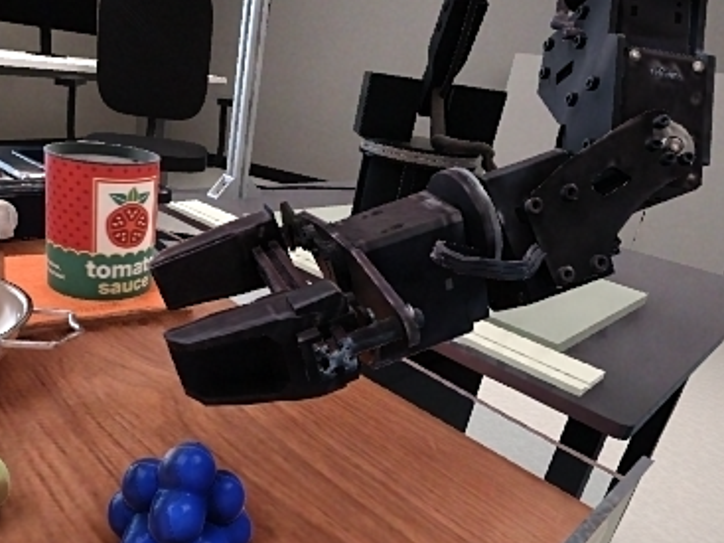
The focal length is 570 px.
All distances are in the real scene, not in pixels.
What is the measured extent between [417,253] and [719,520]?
159.9cm

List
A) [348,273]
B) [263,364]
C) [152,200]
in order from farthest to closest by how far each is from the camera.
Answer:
1. [152,200]
2. [348,273]
3. [263,364]

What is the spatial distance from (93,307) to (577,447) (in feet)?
1.214

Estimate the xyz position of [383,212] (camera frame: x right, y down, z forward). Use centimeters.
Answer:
(0.5, -2.0, 20.2)

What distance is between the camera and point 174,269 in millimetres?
200

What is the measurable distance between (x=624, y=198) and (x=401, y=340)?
9.1 cm

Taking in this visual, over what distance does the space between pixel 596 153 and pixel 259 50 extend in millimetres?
517

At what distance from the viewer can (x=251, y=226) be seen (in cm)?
20.8

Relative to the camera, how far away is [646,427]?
0.764m

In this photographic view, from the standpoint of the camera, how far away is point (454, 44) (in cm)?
43.8

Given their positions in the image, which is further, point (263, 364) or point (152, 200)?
point (152, 200)

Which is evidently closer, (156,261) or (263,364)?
(263,364)

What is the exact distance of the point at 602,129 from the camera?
8.41 inches

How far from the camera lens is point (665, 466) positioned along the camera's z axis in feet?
5.356

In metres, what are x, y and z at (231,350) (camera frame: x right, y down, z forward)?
(-0.038, 0.023, 0.157)

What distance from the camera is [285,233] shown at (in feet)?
0.751

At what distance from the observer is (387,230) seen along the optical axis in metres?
0.189
